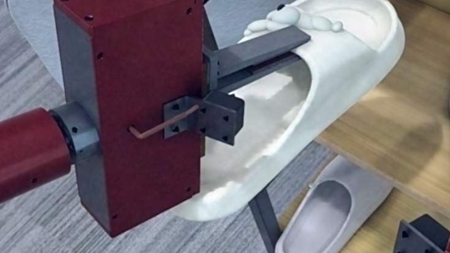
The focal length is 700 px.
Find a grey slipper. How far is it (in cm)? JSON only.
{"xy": [318, 220], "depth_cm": 111.8}
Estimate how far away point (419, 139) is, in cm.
75.7
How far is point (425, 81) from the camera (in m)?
0.801
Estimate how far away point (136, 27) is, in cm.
38.7
